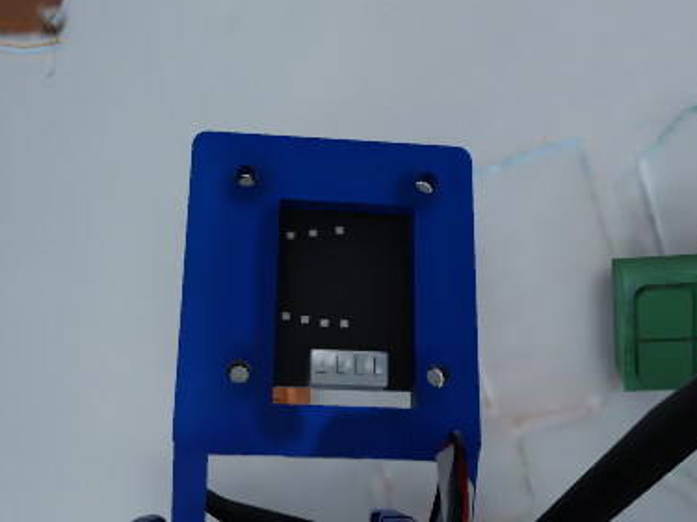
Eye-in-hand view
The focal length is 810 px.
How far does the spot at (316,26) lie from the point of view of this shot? 8.9 inches
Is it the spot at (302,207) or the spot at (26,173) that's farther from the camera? The spot at (26,173)
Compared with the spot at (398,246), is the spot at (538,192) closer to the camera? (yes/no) No
